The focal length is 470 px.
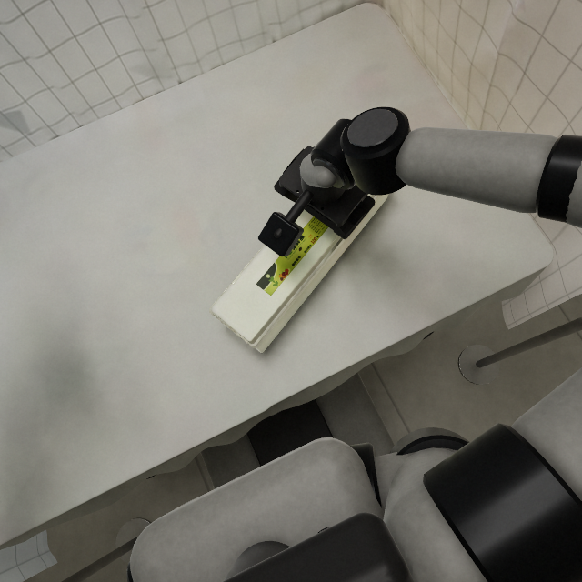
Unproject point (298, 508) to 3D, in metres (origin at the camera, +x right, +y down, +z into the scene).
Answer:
(0.006, 0.161, 0.349)

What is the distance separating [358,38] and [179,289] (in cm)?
57.5

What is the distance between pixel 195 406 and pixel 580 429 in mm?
561

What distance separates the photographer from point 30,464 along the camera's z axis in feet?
2.318

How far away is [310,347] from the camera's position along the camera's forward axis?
730 millimetres

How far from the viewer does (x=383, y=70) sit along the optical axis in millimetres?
863

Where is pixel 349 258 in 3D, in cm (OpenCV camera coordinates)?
(9.5, -5.2, 76.6)

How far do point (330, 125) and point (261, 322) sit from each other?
399mm

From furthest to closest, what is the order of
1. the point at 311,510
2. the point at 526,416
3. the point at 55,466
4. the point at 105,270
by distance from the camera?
the point at 105,270
the point at 55,466
the point at 311,510
the point at 526,416

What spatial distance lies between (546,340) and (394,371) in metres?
0.526

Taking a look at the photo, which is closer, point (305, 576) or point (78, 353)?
point (305, 576)

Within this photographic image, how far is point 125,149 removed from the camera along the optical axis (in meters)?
0.849

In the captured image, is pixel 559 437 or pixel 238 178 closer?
pixel 559 437

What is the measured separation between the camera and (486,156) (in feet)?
1.210

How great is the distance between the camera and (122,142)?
33.62 inches

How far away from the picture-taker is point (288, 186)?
0.606 meters

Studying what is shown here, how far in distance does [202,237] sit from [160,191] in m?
0.118

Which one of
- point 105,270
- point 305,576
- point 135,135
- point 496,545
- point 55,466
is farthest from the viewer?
point 135,135

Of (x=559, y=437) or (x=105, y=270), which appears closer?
(x=559, y=437)

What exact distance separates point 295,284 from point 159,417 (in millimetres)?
291

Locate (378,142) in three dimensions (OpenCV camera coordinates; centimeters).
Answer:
(7.7, -13.0, 41.4)

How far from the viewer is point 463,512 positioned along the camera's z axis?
25.1 centimetres

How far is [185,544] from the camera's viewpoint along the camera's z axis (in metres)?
0.348
